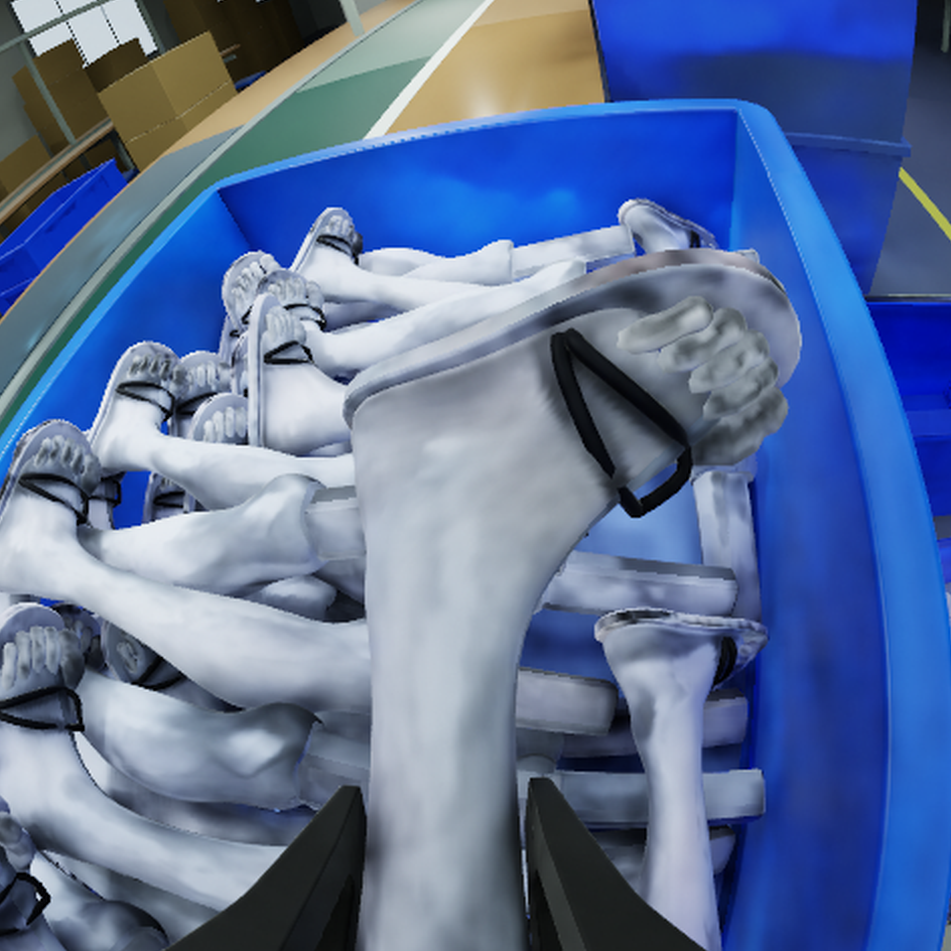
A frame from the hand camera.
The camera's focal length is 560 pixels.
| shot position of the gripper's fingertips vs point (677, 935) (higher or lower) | Higher |
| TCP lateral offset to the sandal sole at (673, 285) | Right by 4 cm |
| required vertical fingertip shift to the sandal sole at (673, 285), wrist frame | Up by 8 cm |
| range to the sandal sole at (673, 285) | 8 cm |
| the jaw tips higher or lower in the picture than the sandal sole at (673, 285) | Lower |
